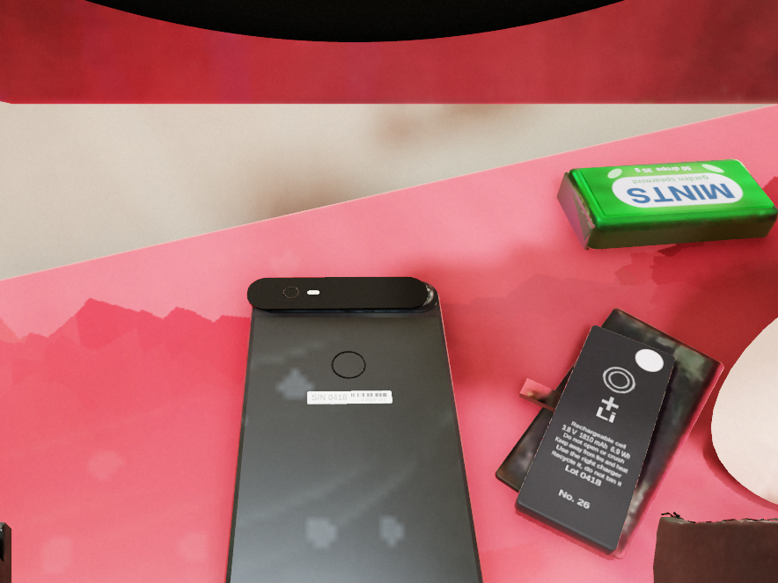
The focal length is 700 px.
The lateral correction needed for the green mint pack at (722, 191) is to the right.
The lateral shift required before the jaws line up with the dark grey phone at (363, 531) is 0.6 centimeters right.
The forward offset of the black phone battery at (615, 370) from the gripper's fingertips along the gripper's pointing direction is 16.4 centimeters.
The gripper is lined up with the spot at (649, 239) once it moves 13.7 centimeters right and 4.3 centimeters up.
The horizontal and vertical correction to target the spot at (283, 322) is 2.4 centimeters left and 1.1 centimeters up.
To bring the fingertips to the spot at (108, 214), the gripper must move 10.7 centimeters left, 5.4 centimeters up and 22.2 centimeters forward.
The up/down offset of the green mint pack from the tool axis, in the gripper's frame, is 6.5 centimeters up.
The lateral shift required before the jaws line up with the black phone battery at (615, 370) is 10.1 centimeters right.
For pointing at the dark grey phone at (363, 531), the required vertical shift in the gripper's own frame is down.
